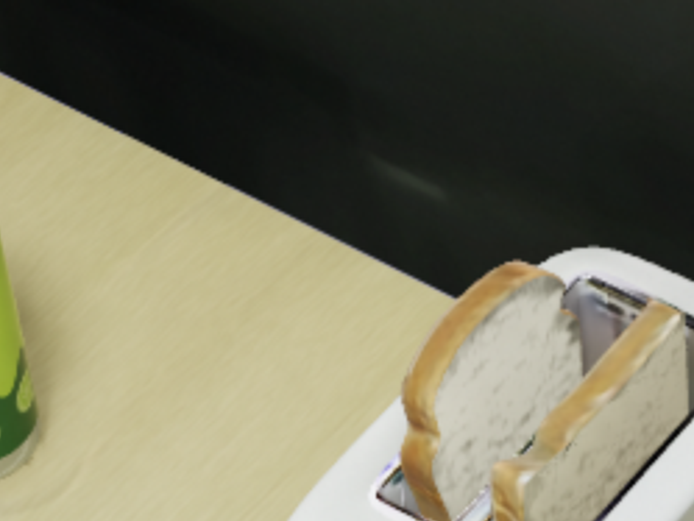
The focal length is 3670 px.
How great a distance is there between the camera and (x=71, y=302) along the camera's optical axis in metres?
1.774

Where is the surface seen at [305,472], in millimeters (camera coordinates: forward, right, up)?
(1684, -19, -97)

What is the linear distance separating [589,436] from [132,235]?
417 mm

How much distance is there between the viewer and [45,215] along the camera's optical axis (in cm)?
181.7

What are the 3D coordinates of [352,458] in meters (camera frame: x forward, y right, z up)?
(1.467, 0.002, -0.079)

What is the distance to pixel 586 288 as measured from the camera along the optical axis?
1.528m

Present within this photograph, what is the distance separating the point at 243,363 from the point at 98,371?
6.9cm

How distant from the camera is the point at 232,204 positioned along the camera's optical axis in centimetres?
181.0

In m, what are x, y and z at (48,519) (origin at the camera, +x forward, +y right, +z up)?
(1.678, -0.136, -0.118)

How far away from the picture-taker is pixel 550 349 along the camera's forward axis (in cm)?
149.3

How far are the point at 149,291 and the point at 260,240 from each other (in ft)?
0.200

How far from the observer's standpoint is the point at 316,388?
1719 millimetres

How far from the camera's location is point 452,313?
1449mm

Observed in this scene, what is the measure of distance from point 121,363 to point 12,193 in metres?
0.134

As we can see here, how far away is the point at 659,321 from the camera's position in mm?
1471

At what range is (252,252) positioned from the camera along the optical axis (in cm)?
178.6

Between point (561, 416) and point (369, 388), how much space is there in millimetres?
284
